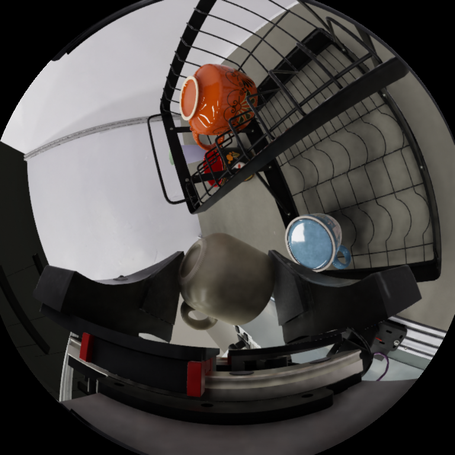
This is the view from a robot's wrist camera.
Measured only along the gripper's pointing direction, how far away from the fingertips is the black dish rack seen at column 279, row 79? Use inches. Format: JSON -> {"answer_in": 11.4}
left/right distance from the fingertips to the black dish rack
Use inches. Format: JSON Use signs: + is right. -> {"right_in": 4.1}
